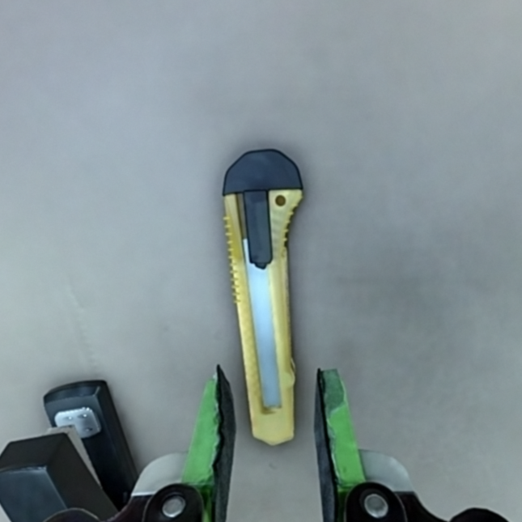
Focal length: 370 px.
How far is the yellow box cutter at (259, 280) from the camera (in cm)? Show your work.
Actual span ≈ 12.5 cm
Opposite edges: (254, 436), (263, 189)
Span in pixels = √((263 - 254)² + (436 - 189)²) = 247 px
Depth = focal length · actual span / span in pixels = 370 · 12.5 / 247 = 18.7 cm
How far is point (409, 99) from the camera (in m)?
0.164
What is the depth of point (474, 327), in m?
0.190
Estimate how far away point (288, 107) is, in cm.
16.5
